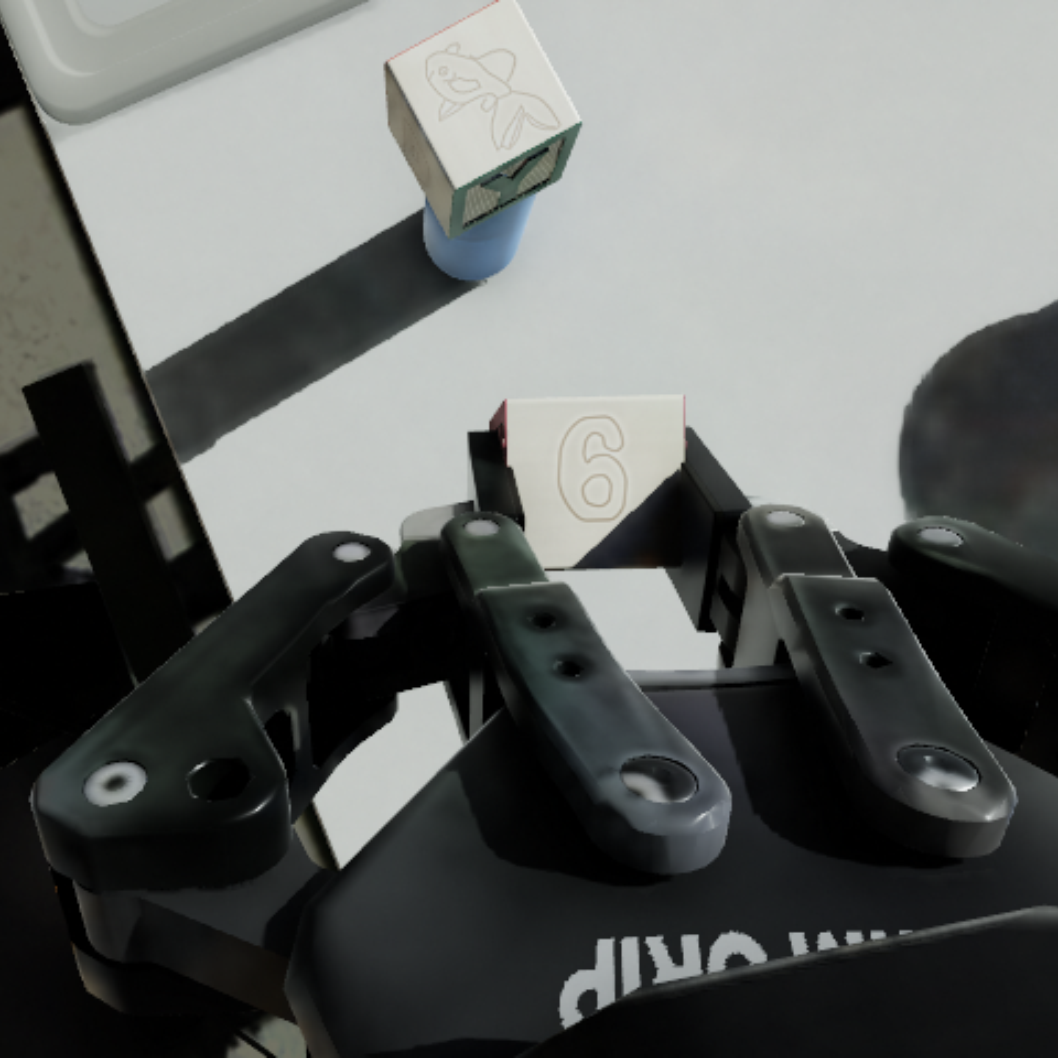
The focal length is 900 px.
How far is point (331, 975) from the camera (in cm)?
7.0
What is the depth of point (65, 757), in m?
0.088
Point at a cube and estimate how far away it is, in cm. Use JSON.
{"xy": [503, 122], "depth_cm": 18.2}
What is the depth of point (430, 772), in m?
0.270
